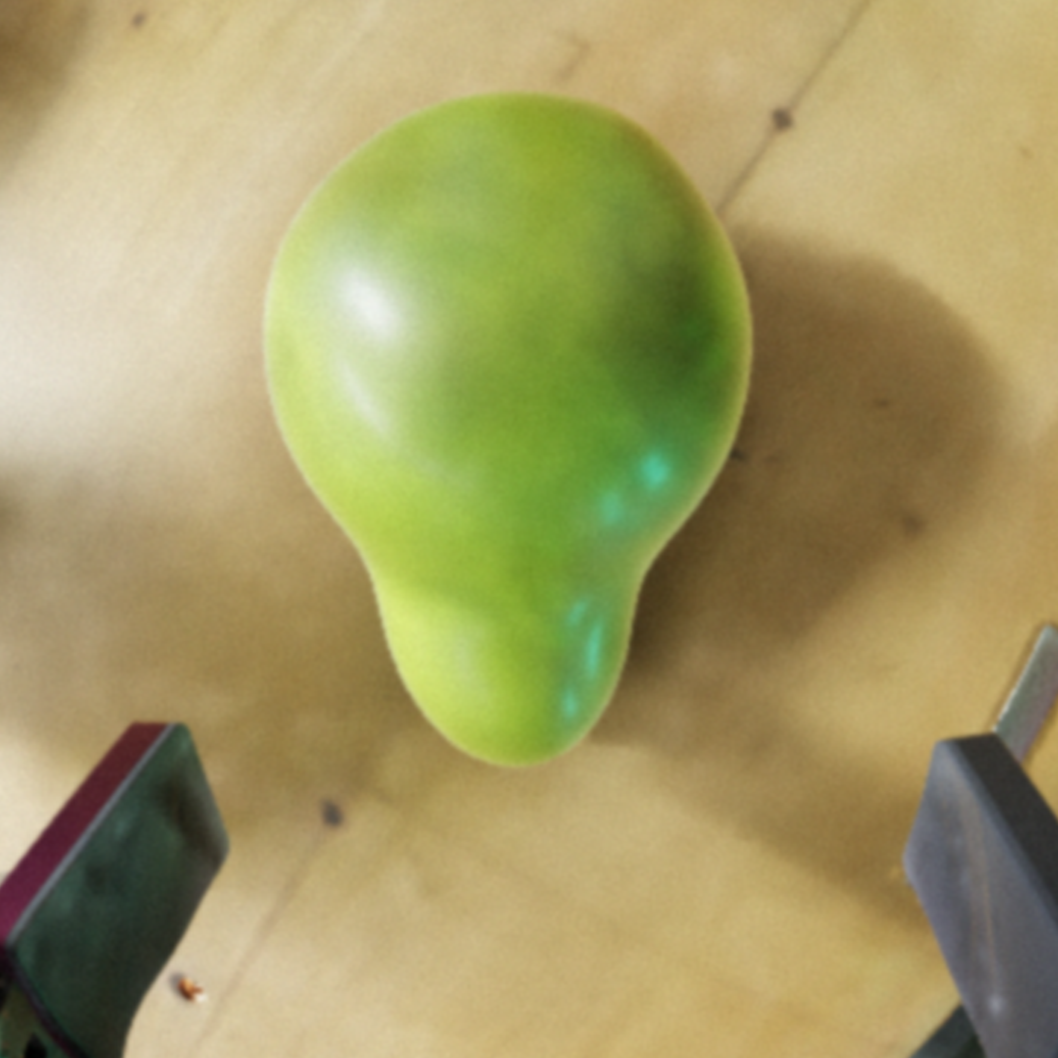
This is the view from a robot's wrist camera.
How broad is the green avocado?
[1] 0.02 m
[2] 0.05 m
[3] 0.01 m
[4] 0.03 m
2
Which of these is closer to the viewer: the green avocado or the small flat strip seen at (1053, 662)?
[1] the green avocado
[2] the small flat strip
1
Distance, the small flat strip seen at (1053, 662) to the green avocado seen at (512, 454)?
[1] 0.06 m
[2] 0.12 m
2
